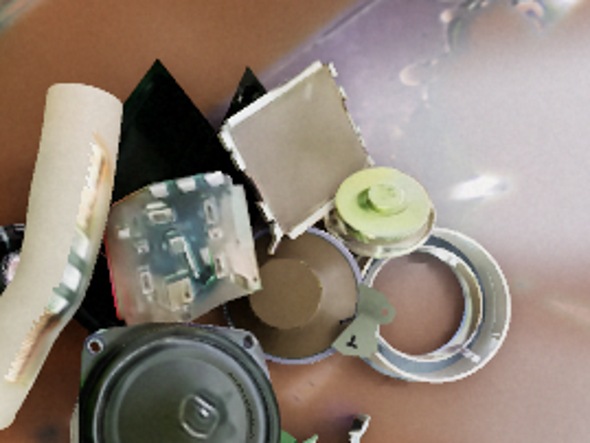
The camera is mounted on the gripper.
**Distance between the small round speaker at pixel 295,310 and the beige bent pipe at pixel 7,367 please
Tell me briefly.**
approx 12.2 cm

**Identify the one closer to the camera: the blue circuit board at pixel 167,235 or the black large speaker at pixel 141,417. Tell me briefly.**
Should be the black large speaker.

**How far does the camera sit from the green round disc at pixel 384,213? Answer in a sentence.**
The camera is 21.9 cm from the green round disc at pixel 384,213.

**Find the distance between the spot at pixel 448,345 and the camera. Answer in a sentence.**
It's 24.1 cm away.

**What depth would a depth sensor at the camera report for the spot at pixel 152,187? Tell me briefly.**
17.4 cm.

**What is the direct line distance between the blue circuit board at pixel 167,235 and the spot at pixel 178,356? Answer in a sentence.**
That's roughly 5.3 cm.

**Which sits closer to the camera, the beige bent pipe at pixel 7,367 or the spot at pixel 358,44, in this frame? Answer in a sentence.**
Pretty sure it's the beige bent pipe at pixel 7,367.

**Give me the range from the camera to the spot at pixel 415,343. Answer in a sentence.**
That's 24.1 cm.

